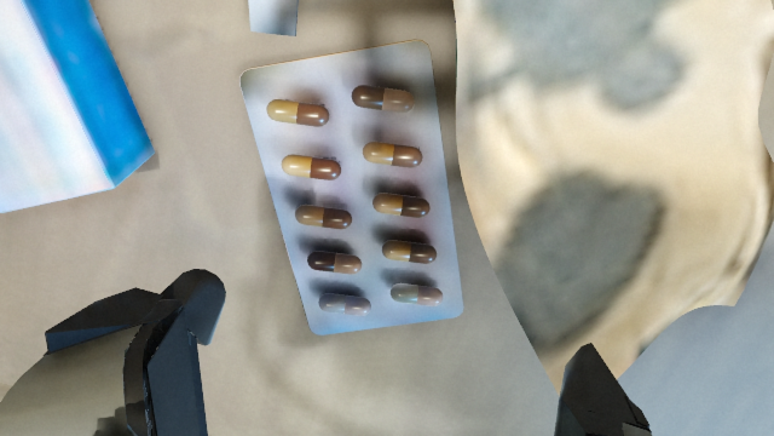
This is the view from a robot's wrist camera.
Tell me the sideways offset of the small blister pack @ (345, 206) relative to the end effector. Measure in centimeters. Just the number. Positive means right.
-1.4
How far must you still advance to be level with pixel (227, 139), in centimeters? Just the number.
5.8
Compute the x-y correction (end-effector frame, no approach) needed to point the gripper at pixel (227, 139). Measure in centimeters. Just the number. Use signs: + is right and up.
[-4.9, 4.1]
Looking through the gripper camera, what's the vertical distance between the gripper's aim line and the small blister pack @ (345, 206), in centimeters? Just the number. Count up as positive.
2.0
What is the remaining forward travel for the fingers to reach pixel (188, 193), in centimeters? Just the number.
6.0
